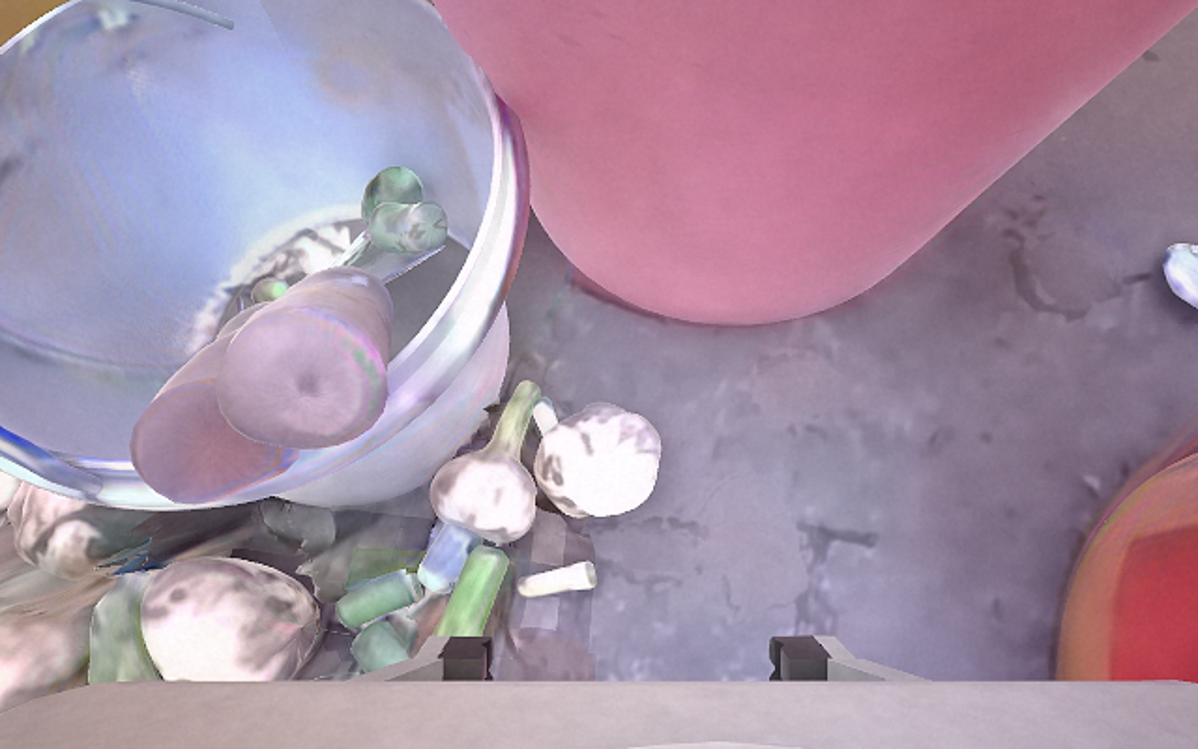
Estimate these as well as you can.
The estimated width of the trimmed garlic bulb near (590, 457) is 48 millimeters.
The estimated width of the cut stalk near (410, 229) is 18 millimeters.
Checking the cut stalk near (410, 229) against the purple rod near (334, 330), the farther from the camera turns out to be the cut stalk.
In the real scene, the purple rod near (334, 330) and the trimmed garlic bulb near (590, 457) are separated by 157 millimeters, point to point.
